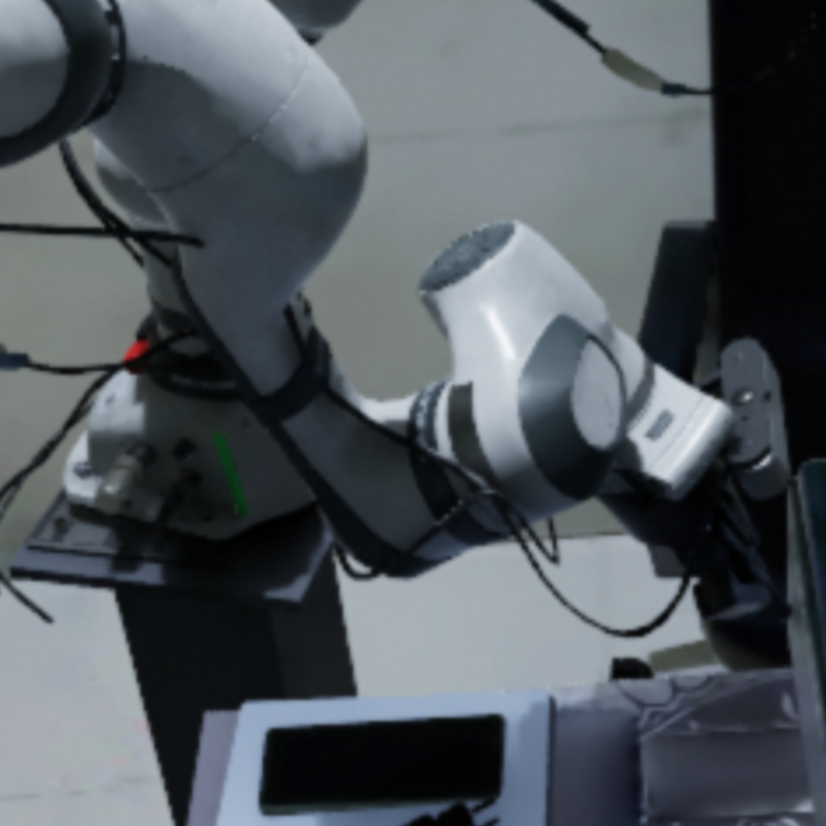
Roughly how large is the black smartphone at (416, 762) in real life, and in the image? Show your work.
Real size ≈ 16.0 cm
Opposite edges: (262, 772), (503, 757)
Size in pixels = sqrt((503 - 262)^2 + (772 - 757)^2) = 241 px
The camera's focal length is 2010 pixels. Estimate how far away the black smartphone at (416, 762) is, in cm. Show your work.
Distance from the camera = focal length * real size / size in pixels = 2010 * 16.0 / 241 = 133.4 cm
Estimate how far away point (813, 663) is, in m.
1.224
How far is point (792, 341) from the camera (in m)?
1.999
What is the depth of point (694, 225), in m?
2.004
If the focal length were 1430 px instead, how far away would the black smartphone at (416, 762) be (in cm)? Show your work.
Distance from the camera = focal length * real size / size in pixels = 1430 * 16.0 / 241 = 94.9 cm
